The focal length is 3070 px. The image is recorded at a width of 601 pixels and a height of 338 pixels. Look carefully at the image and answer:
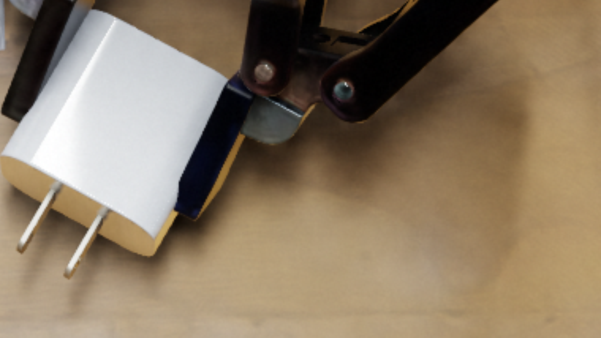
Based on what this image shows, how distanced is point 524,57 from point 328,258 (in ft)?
0.235

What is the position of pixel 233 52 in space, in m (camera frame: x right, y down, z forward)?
(-0.016, -0.029, 0.754)

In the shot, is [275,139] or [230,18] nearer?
[275,139]

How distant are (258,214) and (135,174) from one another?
43 millimetres

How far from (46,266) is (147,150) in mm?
43

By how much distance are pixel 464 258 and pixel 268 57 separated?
0.083 metres

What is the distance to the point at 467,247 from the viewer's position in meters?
0.743

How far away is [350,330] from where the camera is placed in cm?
73.5

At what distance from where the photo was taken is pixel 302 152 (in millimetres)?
747

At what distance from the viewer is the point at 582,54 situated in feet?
2.494

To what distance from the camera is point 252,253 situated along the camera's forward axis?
2.424 feet

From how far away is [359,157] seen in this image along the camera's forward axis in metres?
0.748

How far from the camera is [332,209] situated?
74.4 cm

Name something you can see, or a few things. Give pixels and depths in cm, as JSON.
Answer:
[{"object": "white charging block", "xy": [106, 95], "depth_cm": 71.6}]

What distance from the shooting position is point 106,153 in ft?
2.336

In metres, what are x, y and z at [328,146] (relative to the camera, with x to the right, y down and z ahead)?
(0.007, -0.006, 0.748)
